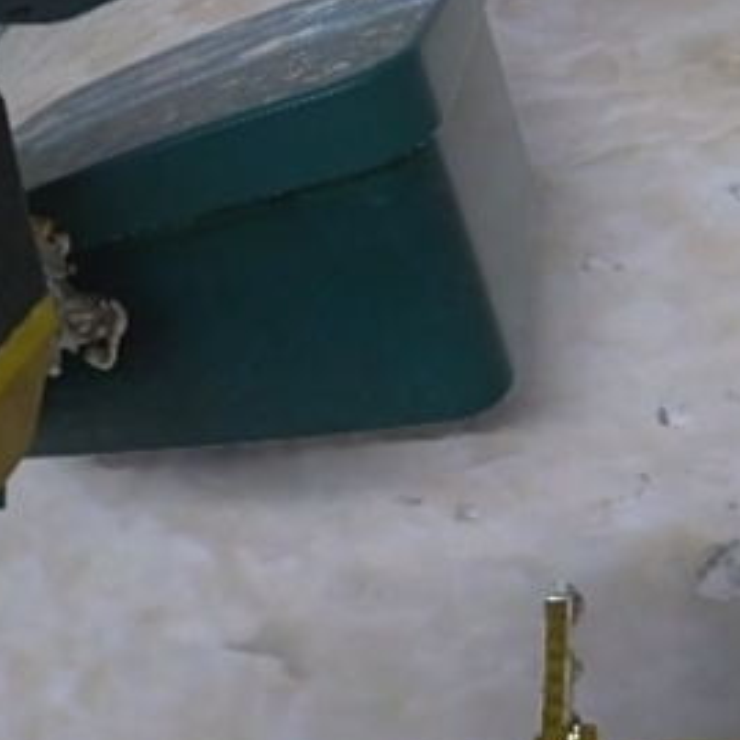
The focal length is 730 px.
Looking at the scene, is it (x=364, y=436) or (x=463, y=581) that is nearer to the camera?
(x=463, y=581)

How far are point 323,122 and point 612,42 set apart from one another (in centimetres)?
19.9

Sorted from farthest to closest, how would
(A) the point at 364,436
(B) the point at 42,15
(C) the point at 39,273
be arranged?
(A) the point at 364,436 → (B) the point at 42,15 → (C) the point at 39,273

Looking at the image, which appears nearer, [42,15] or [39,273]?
[39,273]

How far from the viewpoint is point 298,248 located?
0.13 meters

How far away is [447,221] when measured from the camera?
0.410 feet

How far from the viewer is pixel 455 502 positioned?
0.18 meters

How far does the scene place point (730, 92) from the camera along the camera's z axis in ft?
0.70

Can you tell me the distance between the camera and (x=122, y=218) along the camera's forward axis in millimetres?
129

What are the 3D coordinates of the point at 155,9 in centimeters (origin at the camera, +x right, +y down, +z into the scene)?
(-16.8, -26.9, 49.0)

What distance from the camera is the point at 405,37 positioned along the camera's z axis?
115 millimetres

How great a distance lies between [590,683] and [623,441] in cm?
5.9

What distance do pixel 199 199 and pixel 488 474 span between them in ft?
0.33

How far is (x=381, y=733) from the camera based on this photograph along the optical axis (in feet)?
0.51

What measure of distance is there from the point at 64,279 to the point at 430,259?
0.08 meters

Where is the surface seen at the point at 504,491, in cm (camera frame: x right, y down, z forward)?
(3.3, 3.0, 17.5)

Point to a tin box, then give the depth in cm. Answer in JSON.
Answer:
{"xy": [356, 202], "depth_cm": 11.9}

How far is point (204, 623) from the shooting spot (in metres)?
0.19
